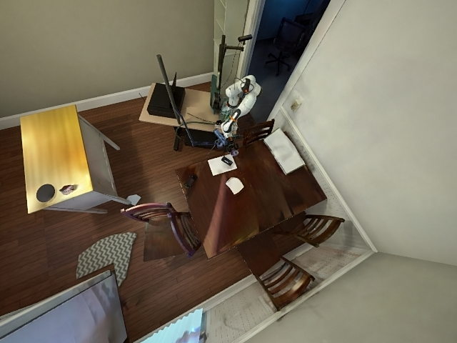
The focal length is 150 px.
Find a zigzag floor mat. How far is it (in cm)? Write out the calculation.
Pixel: (119, 243)
Edge pixels: (83, 251), (129, 260)
Span in the image = sqrt((129 - 83)**2 + (260 - 251)**2) = 47 px
True span ~ 59.6 cm
Distance = focal length * true span / span in the image = 150 * 59.6 / 47 = 190.2 cm
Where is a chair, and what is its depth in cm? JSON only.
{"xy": [264, 253], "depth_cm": 176.8}
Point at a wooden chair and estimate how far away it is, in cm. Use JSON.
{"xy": [248, 132], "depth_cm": 175.8}
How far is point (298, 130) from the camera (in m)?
1.81
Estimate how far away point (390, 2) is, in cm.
83.5
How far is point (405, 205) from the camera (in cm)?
110.6
